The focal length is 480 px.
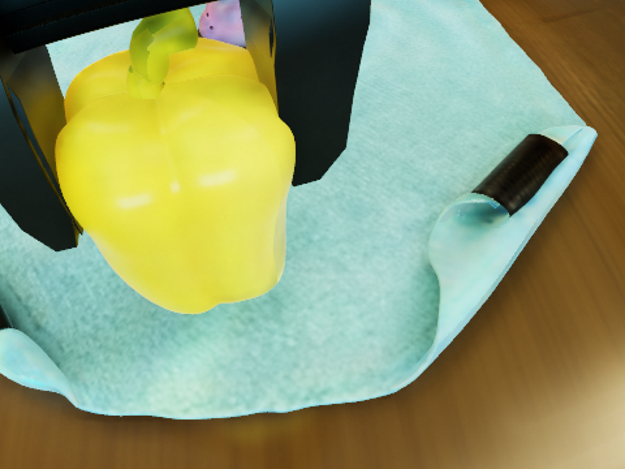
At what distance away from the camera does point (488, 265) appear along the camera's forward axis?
0.135 meters

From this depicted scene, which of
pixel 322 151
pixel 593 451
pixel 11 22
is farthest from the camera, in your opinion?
pixel 593 451

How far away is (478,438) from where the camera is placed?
115 mm

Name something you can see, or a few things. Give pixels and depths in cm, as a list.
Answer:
- yellow bell pepper [197, 206]: 7.5 cm

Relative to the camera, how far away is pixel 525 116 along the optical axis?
7.47 inches

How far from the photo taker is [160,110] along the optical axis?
0.246ft

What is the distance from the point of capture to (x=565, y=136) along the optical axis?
0.556ft

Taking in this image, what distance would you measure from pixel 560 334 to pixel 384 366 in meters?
0.056

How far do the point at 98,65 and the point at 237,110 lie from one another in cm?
3.3

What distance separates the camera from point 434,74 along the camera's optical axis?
21.1 cm

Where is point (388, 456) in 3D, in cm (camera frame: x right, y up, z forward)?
(2.0, -5.8, 11.4)

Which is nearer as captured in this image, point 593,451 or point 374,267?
point 593,451

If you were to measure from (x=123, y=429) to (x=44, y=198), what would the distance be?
7.7 centimetres

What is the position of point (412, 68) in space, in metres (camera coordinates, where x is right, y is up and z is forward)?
(0.049, 0.078, 0.215)

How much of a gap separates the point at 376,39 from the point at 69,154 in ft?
0.651

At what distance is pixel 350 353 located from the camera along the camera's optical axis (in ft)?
0.427

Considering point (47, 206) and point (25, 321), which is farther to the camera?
point (25, 321)

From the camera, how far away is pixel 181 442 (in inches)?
4.62
